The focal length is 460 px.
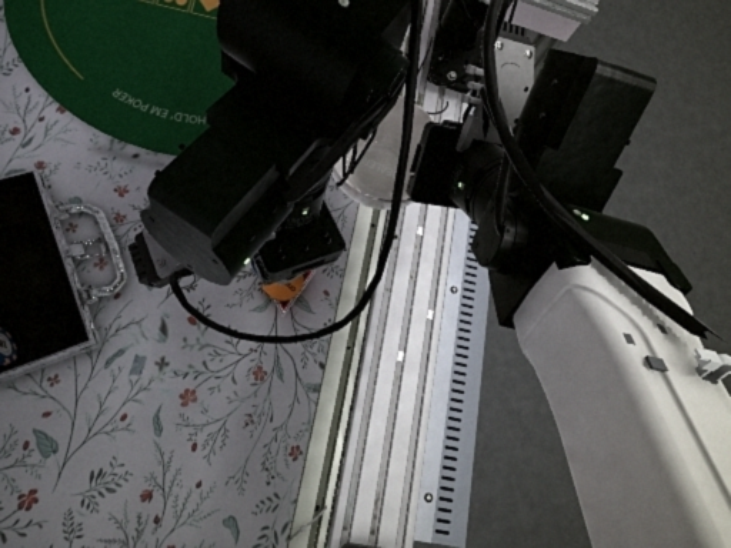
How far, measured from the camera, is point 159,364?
48.5 centimetres

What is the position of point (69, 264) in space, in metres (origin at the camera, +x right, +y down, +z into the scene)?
(-0.311, -0.010, 0.478)

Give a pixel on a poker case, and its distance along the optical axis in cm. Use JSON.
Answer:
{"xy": [39, 336], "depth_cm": 46.7}

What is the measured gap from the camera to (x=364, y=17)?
19.0 centimetres

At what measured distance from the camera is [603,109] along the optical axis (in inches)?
9.65

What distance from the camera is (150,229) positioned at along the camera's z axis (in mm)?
242

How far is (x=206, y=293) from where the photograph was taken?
0.52 m

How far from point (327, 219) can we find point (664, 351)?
247 mm

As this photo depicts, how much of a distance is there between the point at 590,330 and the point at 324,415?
0.40 meters

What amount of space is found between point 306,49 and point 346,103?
28 millimetres

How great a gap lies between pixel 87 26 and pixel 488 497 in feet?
4.43

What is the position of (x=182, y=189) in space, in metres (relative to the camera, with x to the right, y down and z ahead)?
(-0.082, -0.038, 0.204)

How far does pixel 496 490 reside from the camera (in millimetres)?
1272

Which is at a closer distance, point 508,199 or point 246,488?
point 508,199

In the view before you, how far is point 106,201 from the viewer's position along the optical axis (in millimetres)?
526

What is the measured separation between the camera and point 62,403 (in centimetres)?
45.6

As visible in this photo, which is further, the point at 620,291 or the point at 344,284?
the point at 344,284

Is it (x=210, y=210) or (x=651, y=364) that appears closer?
(x=651, y=364)
